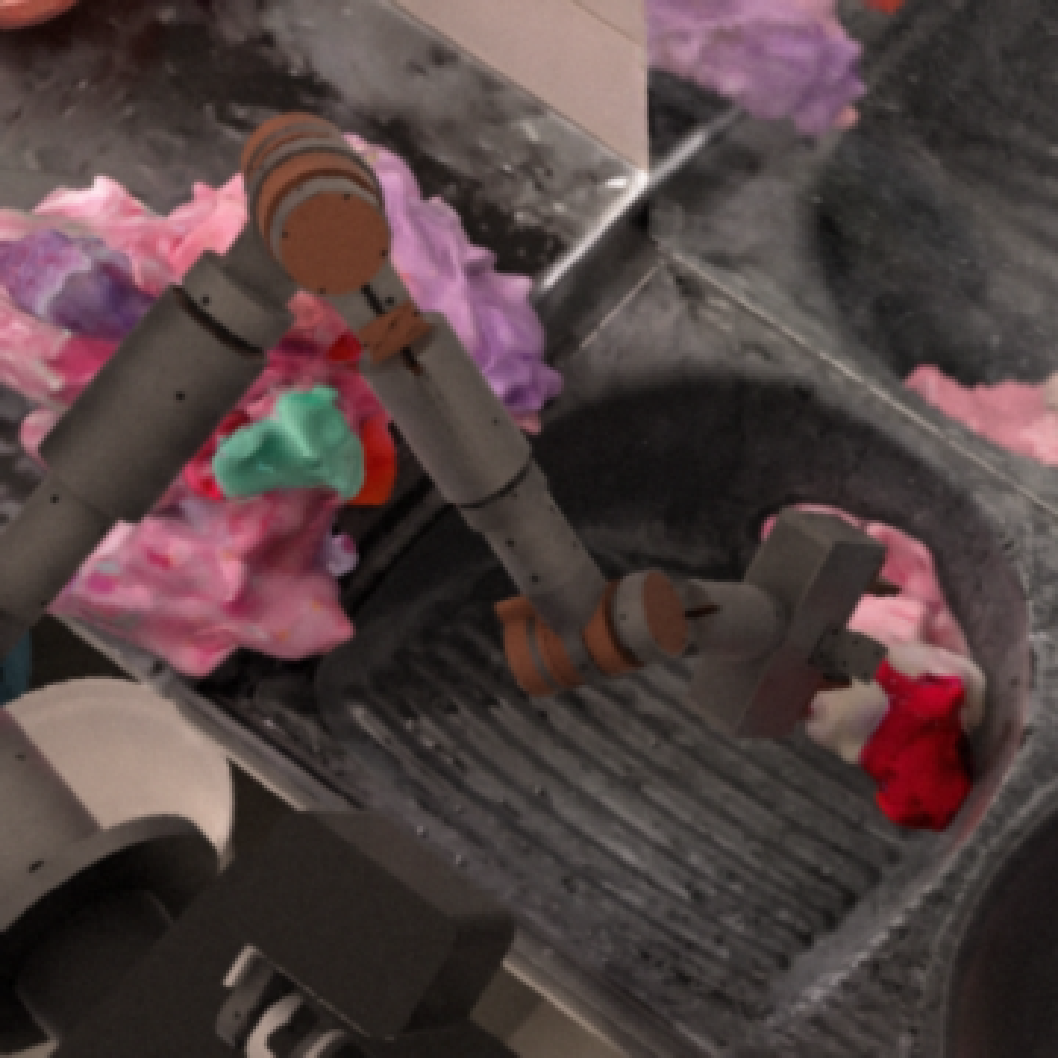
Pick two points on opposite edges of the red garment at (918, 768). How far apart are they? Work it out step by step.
True size ≈ 10.2 cm
Endpoints: (910, 828), (930, 682)
Size in the image = √((930 - 910)² + (828 - 682)²) = 147 px
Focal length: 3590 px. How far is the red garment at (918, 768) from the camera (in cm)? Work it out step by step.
Distance = focal length · true size / size in the image = 3590 · 10.2 / 147 = 249.1 cm
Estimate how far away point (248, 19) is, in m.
2.652
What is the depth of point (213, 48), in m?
2.640
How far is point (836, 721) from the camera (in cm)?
248.6
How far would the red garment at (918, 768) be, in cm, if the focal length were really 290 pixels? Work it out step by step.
Distance = focal length · true size / size in the image = 290 · 10.2 / 147 = 20.1 cm
